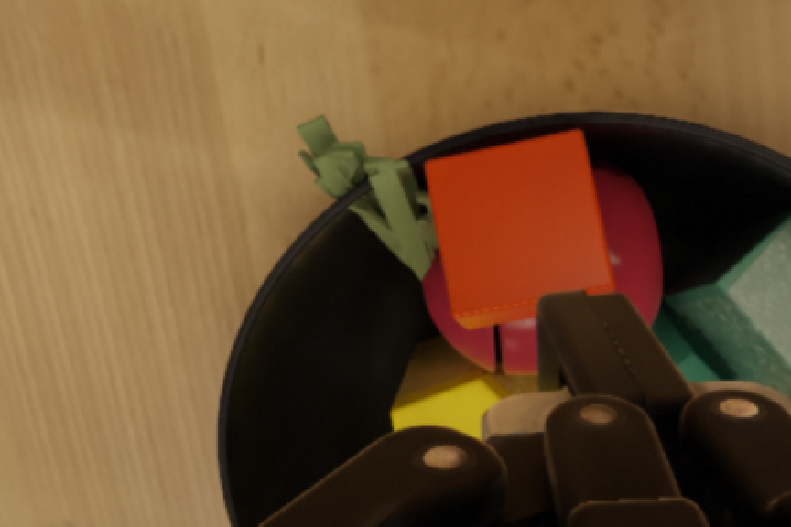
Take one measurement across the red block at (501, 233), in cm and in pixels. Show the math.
True span ≈ 3.2 cm
Edges: (439, 247), (600, 213)
Apparent span = √((600 − 439)² + (247 − 213)²) = 165 px
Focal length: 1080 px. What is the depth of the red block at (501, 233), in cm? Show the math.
Distance = focal length × true span ÷ apparent span = 1080 × 3.2 ÷ 165 = 20.9 cm
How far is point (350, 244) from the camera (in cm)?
27.2
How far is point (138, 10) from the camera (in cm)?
28.6
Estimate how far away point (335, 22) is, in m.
0.282
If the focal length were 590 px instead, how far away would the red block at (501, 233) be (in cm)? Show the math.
Distance = focal length × true span ÷ apparent span = 590 × 3.2 ÷ 165 = 11.4 cm
